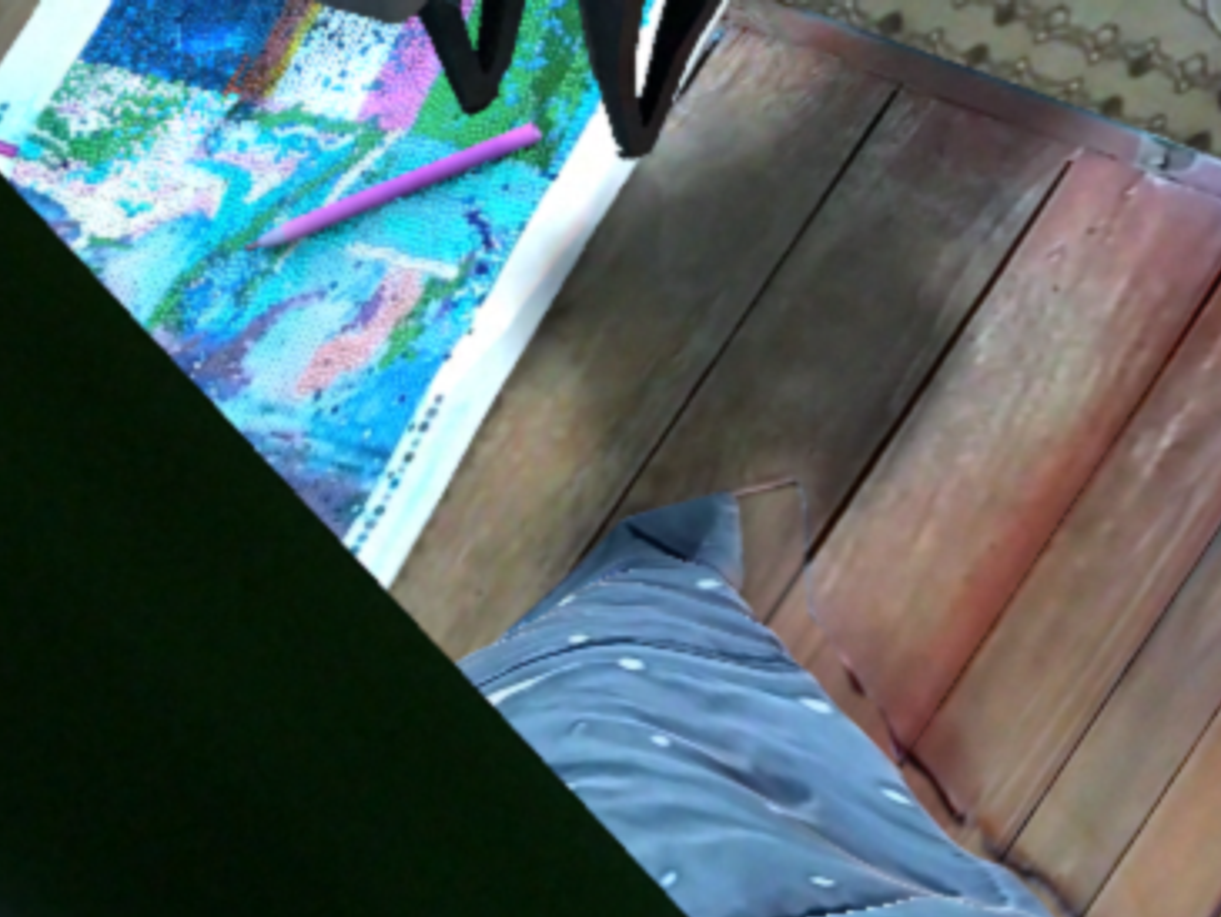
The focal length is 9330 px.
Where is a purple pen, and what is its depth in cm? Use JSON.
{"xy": [342, 205], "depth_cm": 330.8}
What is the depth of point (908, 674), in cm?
309.1
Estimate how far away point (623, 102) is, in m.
2.941
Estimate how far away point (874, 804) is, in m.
3.017
